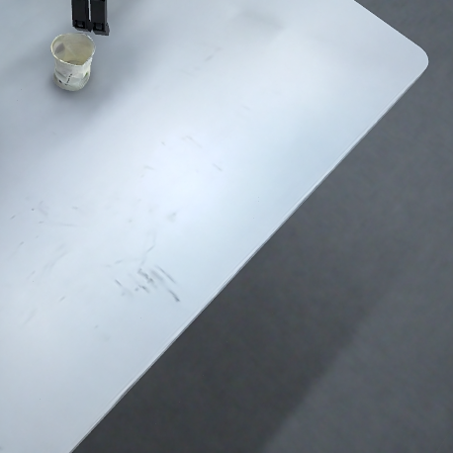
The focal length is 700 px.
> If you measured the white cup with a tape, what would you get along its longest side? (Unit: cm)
around 9.2cm
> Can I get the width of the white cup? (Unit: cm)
around 5.5cm
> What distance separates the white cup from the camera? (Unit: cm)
around 114.2cm
